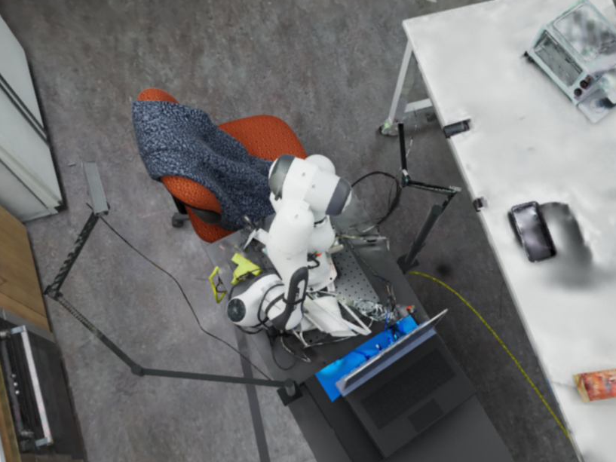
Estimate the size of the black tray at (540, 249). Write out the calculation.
True size ≈ 23.2 cm
Edges: (523, 203), (544, 259)
Size in the image = sqrt((544 - 523)^2 + (259 - 203)^2) = 60 px
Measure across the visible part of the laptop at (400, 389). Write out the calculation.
True size ≈ 38.4 cm
Edges: (357, 418), (451, 355)
Size in the image = sqrt((451 - 357)^2 + (418 - 355)^2) = 113 px
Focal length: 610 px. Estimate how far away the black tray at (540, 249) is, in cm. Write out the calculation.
Depth = focal length * true size / size in the image = 610 * 23.2 / 60 = 235.9 cm
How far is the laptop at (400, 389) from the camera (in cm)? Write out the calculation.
Depth = focal length * true size / size in the image = 610 * 38.4 / 113 = 207.3 cm
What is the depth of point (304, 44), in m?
3.36
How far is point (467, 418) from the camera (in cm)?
217.1
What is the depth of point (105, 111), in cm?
310.3
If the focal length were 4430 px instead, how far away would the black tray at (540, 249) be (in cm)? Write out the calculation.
Depth = focal length * true size / size in the image = 4430 * 23.2 / 60 = 1712.9 cm
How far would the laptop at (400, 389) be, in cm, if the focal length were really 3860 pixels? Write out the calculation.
Depth = focal length * true size / size in the image = 3860 * 38.4 / 113 = 1311.7 cm
